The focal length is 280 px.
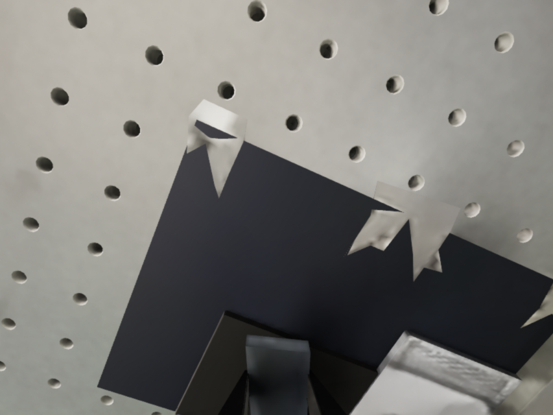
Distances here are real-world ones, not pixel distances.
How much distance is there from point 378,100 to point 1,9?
122 mm

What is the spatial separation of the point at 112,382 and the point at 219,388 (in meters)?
0.05

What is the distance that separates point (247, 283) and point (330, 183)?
52 mm

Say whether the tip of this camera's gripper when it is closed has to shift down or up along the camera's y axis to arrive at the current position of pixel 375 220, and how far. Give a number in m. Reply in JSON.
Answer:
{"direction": "up", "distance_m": 0.049}

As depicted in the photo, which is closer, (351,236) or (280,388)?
(280,388)

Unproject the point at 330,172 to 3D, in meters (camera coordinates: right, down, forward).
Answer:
(0.019, -0.013, 0.101)

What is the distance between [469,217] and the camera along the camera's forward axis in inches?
4.25

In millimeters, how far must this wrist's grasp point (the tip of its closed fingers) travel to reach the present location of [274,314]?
28

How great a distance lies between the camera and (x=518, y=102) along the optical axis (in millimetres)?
96

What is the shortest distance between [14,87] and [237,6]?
0.08 metres

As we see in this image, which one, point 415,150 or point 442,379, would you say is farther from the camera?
point 442,379

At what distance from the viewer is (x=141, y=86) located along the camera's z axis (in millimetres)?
89

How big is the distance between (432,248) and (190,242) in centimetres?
9.4

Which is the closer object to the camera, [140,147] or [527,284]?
[140,147]

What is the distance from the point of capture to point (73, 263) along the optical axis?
107 millimetres

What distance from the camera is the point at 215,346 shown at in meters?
0.12

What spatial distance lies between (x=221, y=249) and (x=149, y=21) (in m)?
0.08

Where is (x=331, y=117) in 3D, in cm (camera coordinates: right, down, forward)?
(1.9, -3.1, 9.5)

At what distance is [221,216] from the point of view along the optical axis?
10.3 cm

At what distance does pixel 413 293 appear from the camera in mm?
116

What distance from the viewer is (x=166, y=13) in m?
0.08

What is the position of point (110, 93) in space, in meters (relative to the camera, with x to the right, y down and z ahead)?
(-0.056, -0.038, 0.090)

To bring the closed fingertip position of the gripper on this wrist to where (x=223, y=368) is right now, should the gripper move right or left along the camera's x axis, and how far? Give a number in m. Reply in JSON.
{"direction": "left", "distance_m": 0.024}

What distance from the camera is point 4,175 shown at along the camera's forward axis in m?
0.10

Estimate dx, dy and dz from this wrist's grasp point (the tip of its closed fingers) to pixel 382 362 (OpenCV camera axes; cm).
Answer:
(4.7, 1.5, 3.5)
